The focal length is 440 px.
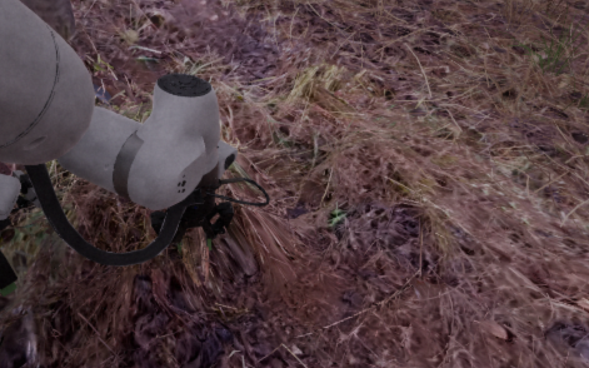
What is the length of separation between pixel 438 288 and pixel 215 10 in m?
1.31

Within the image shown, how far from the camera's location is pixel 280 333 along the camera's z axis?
80.7 cm

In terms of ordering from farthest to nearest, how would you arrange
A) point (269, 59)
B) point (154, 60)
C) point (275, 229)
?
1. point (269, 59)
2. point (154, 60)
3. point (275, 229)

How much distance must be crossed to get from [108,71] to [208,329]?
0.90 meters

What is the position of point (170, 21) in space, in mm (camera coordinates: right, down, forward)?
(-441, -573, 1570)

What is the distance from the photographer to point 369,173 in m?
1.11

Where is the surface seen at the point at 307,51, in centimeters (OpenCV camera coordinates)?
(3.9, -44.5, 152.9)

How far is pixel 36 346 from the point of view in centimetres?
70.9

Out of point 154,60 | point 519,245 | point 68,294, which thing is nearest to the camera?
point 68,294

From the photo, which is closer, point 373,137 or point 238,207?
point 238,207

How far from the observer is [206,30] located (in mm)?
1589

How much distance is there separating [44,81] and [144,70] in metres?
1.17

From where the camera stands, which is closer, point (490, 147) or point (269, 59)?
point (490, 147)

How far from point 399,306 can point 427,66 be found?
0.94m

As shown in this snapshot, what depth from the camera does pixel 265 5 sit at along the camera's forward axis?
5.604 feet

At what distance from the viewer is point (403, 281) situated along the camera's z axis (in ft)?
3.05

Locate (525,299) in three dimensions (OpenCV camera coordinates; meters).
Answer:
(0.449, 0.227, 0.891)

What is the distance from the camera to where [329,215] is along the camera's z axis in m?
1.02

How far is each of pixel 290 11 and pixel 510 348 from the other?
4.348 ft

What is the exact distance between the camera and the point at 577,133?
1342 mm

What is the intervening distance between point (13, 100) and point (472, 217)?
38.11 inches

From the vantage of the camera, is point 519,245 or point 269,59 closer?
point 519,245

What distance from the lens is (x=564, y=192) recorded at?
3.799ft
